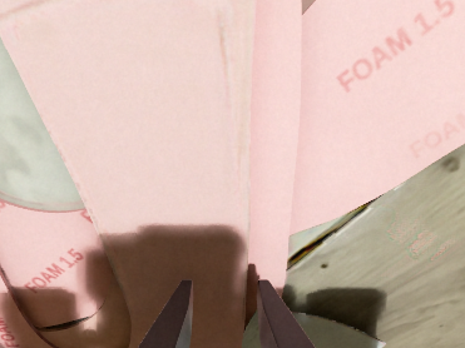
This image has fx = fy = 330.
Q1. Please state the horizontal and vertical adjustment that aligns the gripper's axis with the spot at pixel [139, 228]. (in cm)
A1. left by 3.6 cm, then up by 1.6 cm

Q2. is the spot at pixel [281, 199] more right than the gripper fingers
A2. yes

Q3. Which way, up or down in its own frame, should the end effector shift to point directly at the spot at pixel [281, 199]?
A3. up

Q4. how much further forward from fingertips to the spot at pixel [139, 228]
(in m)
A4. 0.017 m

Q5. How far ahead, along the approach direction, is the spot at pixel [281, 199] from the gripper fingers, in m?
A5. 0.020 m

